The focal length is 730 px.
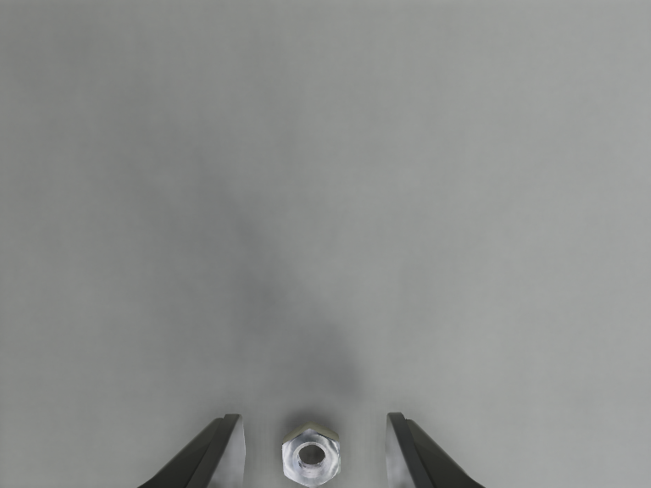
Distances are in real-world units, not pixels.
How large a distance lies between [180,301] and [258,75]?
2.01 inches

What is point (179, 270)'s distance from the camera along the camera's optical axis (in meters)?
0.16

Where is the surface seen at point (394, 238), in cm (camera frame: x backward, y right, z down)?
(-15.7, 1.5, -0.1)

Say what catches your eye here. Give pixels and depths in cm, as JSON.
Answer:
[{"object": "hex nut", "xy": [314, 480], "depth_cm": 16.1}]

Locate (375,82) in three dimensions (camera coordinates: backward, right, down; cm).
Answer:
(-15.1, 1.0, -3.3)

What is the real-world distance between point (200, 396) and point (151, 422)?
0.01 meters

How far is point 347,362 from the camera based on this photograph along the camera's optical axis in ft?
0.53

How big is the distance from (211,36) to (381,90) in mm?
37

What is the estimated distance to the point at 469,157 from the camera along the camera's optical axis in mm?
153

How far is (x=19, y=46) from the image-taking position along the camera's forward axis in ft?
0.49

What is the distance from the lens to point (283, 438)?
163 millimetres

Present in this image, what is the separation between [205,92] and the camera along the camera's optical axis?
0.15 meters

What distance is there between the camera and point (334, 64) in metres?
0.15

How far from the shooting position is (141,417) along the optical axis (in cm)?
16.4

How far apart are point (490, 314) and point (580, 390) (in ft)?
0.09
